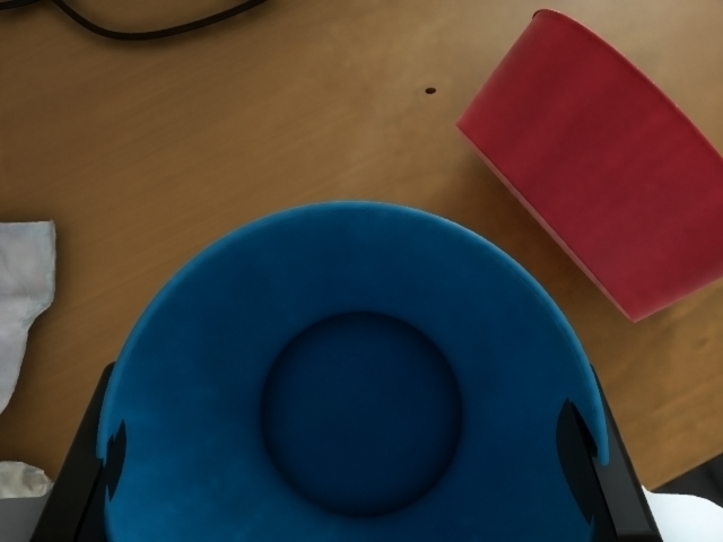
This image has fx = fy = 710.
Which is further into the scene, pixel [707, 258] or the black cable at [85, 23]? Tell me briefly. the black cable at [85, 23]
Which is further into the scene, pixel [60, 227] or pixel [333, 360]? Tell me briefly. pixel [60, 227]
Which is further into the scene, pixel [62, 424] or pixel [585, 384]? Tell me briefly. pixel [62, 424]
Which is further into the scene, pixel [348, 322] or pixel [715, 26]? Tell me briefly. pixel [715, 26]
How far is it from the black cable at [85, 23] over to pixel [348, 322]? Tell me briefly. Around 21.2 cm.
